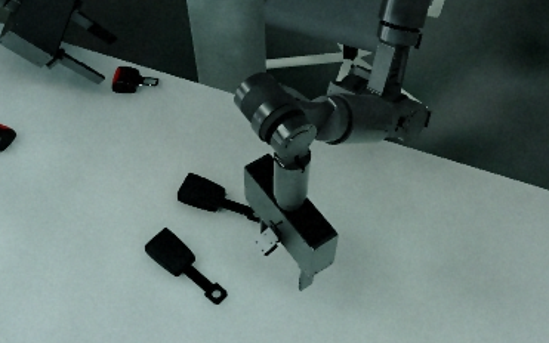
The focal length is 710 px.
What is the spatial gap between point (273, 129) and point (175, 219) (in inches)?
17.91

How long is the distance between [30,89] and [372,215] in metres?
0.710

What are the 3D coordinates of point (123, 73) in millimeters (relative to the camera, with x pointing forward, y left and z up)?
(1409, 292, 192)

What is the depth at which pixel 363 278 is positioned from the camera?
118.9 cm

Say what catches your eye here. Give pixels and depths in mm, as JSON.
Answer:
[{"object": "seat belt tongue", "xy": [129, 83], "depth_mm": 1399}]

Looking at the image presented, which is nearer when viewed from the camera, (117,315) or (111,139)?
(117,315)

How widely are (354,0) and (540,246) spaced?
1001 mm

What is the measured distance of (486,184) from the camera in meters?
1.290

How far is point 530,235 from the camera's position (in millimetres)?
1228

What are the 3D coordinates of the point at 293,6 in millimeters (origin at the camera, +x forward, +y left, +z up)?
(1956, -54, 458)

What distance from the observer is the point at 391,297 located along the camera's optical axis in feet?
3.835

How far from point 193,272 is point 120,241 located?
14.2cm

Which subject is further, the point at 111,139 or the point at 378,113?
the point at 111,139

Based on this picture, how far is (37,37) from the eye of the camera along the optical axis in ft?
4.118

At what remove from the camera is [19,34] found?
4.039 feet

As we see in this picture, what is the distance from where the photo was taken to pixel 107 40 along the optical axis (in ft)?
4.609

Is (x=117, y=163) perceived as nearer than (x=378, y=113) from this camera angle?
No

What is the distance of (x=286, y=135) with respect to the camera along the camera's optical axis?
32.96 inches
